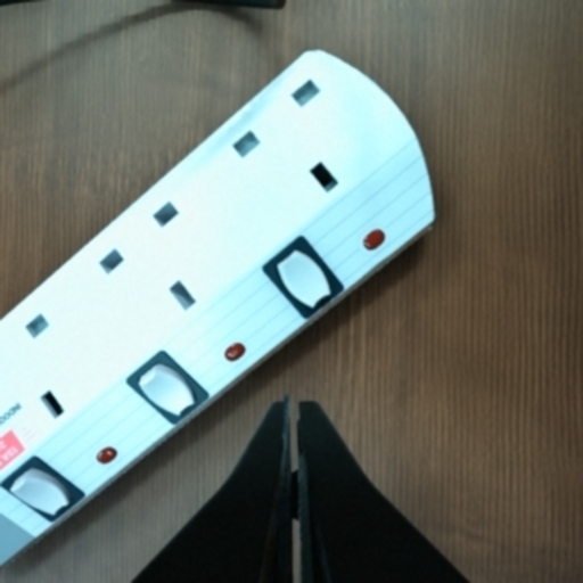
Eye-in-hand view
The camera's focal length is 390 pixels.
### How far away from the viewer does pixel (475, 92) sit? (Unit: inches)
5.2 in

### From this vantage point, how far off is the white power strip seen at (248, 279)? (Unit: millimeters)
116 mm

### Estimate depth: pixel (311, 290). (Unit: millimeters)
115 mm

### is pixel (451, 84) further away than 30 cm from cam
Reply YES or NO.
NO

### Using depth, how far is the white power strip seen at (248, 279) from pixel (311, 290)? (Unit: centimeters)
1.9 cm

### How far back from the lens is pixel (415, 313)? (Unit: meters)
0.134 m

